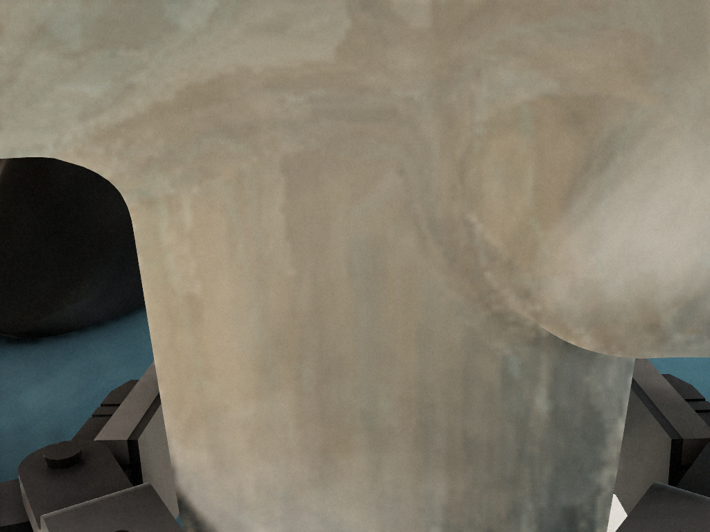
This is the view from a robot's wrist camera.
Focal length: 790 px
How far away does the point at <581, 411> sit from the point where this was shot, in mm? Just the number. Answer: 96
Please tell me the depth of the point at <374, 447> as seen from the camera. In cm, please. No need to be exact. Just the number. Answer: 9
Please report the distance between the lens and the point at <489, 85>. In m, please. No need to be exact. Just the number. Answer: 0.06
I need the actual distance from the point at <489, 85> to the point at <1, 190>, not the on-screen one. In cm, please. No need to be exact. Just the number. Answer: 34
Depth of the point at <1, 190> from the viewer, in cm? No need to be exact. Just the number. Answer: 36
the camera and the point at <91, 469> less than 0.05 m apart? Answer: nope
